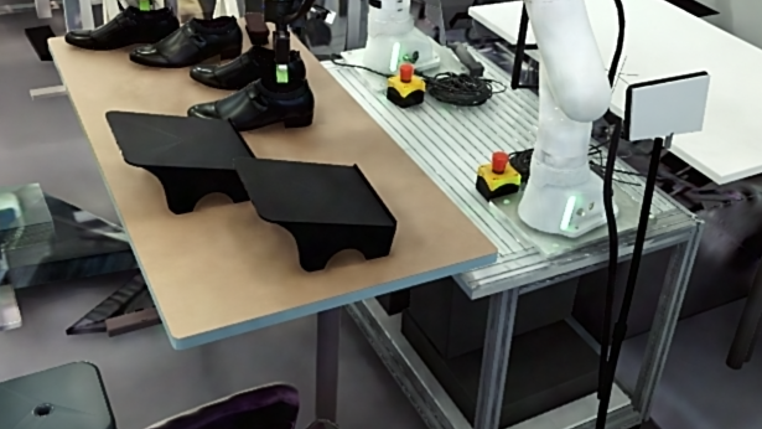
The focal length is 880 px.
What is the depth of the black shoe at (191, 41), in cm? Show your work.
Actual size ~ 26.9 cm
Opposite edges: (130, 53), (242, 32)
Apparent size = sqrt((242 - 130)**2 + (53 - 32)**2) = 114 px
Distance from the camera = focal length * actual size / apparent size = 880 * 26.9 / 114 = 207.6 cm
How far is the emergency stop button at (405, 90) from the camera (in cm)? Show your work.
Actual size ~ 11.4 cm
Opposite edges: (405, 64), (405, 107)
Apparent size = 107 - 64 = 43 px
Distance from the camera = focal length * actual size / apparent size = 880 * 11.4 / 43 = 233.3 cm
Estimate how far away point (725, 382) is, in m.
2.64
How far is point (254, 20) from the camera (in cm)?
233.4
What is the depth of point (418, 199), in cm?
174.6
